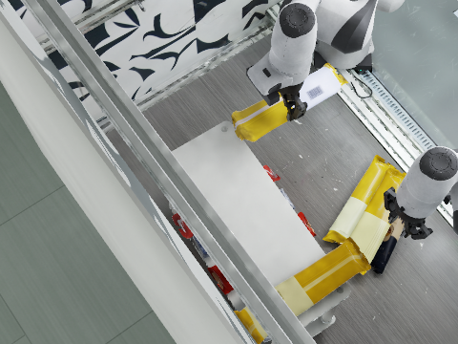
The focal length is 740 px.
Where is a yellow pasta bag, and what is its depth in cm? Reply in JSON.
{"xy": [371, 182], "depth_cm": 203.9}
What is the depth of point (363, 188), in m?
2.03
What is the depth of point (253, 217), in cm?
165.4
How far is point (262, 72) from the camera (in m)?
1.52
